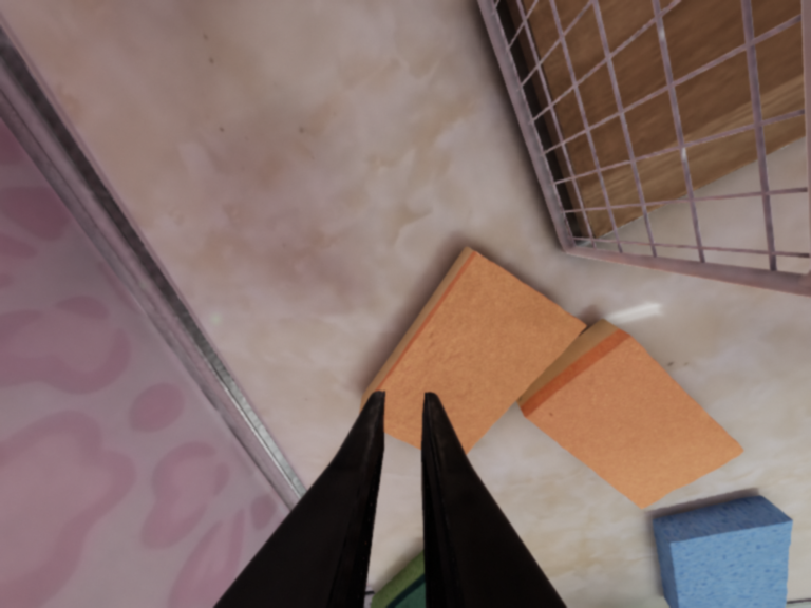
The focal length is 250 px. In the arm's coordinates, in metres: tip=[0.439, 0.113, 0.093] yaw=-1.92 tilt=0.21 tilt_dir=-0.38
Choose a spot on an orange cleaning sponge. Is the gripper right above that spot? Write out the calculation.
Orange cleaning sponge: pixel (611, 383)
Spot straight below the gripper: (406, 357)
Offset right in the picture ≈ 0.107 m
Offset up in the picture ≈ -0.009 m
Picture right, in the arm's axes = (cos(yaw), sin(yaw)) = (cos(-1.92), sin(-1.92)) = (-0.342, -0.940)
Picture up, in the arm's axes = (-sin(yaw), cos(yaw)) = (0.940, -0.342)
Move = offset right × picture right + offset up × picture up = 0.107 × (-0.342, -0.940) + (-0.009) × (0.940, -0.342) = (-0.045, -0.098) m
New position = tip + move = (0.439, 0.113) + (-0.045, -0.098) = (0.394, 0.015) m
Distance to move = √((-0.045)² + (-0.098)²) = 0.108 m
Lined up (within 0.02 m)? 0.108 ≥ 0.02, so no
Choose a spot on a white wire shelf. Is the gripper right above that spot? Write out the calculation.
White wire shelf: pixel (496, 34)
Spot straight below the gripper: (406, 357)
Offset right in the picture ≈ 0.030 m
Offset up in the picture ≈ 0.133 m
Picture right, in the arm's axes = (cos(yaw), sin(yaw)) = (cos(-1.92), sin(-1.92)) = (-0.342, -0.940)
Picture up, in the arm's axes = (-sin(yaw), cos(yaw)) = (0.940, -0.342)
Move = offset right × picture right + offset up × picture up = 0.030 × (-0.342, -0.940) + 0.133 × (0.940, -0.342) = (0.115, -0.074) m
New position = tip + move = (0.439, 0.113) + (0.115, -0.074) = (0.554, 0.039) m
Distance to move = √(0.115² + (-0.074)²) = 0.137 m
Lined up (within 0.02 m)? 0.137 ≥ 0.02, so no
